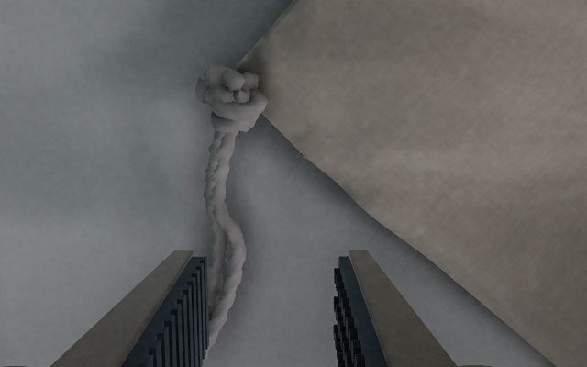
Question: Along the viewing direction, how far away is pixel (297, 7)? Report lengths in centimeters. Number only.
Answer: 11.7

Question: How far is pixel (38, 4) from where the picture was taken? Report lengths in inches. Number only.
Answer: 6.3

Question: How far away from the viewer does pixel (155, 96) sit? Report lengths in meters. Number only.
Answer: 0.156

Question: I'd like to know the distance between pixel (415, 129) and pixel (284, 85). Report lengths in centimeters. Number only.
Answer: 3.3

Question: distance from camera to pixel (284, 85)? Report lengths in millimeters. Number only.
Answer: 118

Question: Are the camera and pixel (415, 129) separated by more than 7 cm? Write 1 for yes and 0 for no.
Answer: 1

